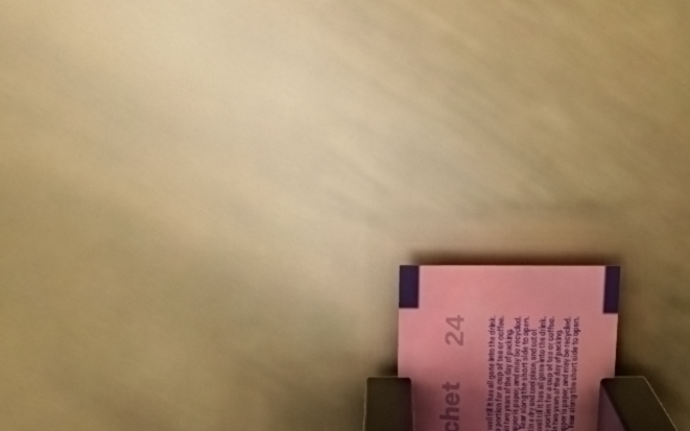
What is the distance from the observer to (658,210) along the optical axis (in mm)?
136

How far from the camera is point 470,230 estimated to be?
138 mm

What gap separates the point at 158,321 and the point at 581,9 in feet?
0.271

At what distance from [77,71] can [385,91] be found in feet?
0.153

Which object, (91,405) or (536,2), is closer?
(536,2)

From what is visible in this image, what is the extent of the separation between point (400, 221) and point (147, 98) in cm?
4.3

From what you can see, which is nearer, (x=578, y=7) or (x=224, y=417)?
(x=578, y=7)

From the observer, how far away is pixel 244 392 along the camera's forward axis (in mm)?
148

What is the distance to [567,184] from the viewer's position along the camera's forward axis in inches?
5.33

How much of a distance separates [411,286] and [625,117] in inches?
1.64

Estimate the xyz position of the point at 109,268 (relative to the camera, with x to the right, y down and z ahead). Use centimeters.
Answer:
(-3.8, 0.8, 14.3)

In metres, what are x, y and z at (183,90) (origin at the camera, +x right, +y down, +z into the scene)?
(-0.024, -0.019, 0.135)

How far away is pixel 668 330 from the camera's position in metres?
0.141

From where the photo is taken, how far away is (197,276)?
14.3cm

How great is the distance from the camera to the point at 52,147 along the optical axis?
0.138 meters

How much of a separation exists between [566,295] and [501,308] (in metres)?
0.010

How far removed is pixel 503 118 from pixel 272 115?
35 mm

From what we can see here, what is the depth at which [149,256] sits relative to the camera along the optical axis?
5.60 inches

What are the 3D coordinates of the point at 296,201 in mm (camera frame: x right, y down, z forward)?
(-7, -2, 138)

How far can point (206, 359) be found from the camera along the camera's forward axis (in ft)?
0.481
